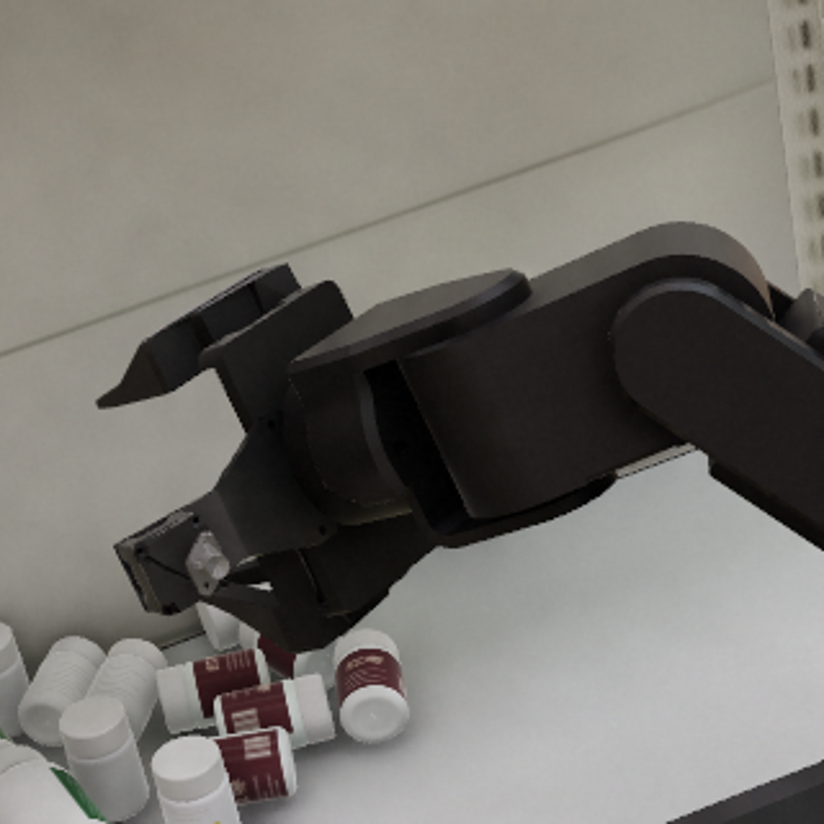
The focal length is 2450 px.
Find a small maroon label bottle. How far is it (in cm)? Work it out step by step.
Pixel: (369, 693)
Opposite edges: (362, 644), (378, 741)
Size in pixels = √((378 - 362)² + (741 - 644)²) = 98 px
Actual size ≈ 4.8 cm
Depth = focal length · actual size / size in pixels = 2450 · 4.8 / 98 = 120.0 cm
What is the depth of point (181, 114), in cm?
117.1
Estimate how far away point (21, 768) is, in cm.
113.8
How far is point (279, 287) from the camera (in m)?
0.863
